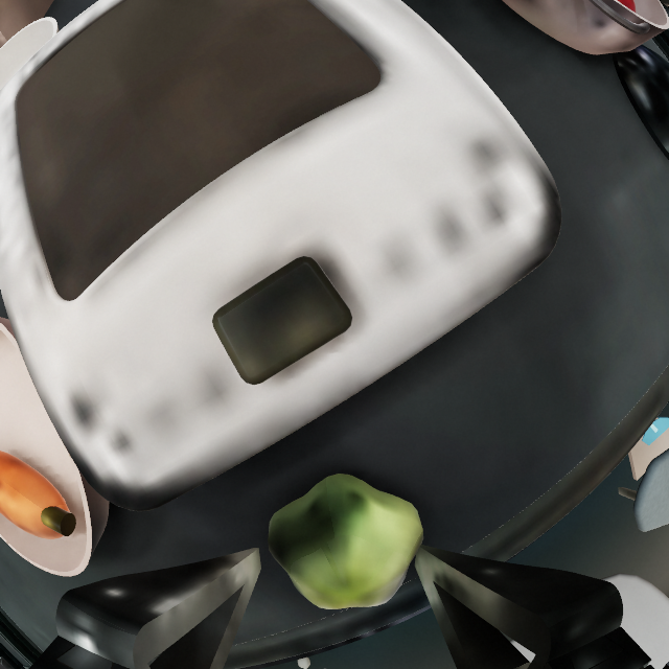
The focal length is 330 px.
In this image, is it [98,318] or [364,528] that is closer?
[98,318]

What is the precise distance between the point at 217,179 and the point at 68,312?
0.053 m

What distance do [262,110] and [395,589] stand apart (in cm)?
14.8

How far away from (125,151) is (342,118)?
0.058 m

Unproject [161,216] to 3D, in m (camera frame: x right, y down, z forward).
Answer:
(-0.042, -0.028, 0.070)

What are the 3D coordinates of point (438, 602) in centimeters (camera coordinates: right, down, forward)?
(3.2, 8.2, 7.6)

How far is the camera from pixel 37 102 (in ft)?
0.217

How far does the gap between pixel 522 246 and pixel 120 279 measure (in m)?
0.096

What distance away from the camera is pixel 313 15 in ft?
0.218

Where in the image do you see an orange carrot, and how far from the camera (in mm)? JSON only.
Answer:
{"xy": [46, 515], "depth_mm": 91}

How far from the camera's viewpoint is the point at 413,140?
6.7 centimetres

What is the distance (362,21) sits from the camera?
0.065m

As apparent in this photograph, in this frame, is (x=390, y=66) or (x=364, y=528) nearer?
(x=390, y=66)

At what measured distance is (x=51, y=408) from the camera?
0.230 feet

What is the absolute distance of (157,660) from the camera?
4.9 cm

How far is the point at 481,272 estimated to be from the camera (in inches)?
2.71

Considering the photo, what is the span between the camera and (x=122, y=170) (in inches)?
2.71
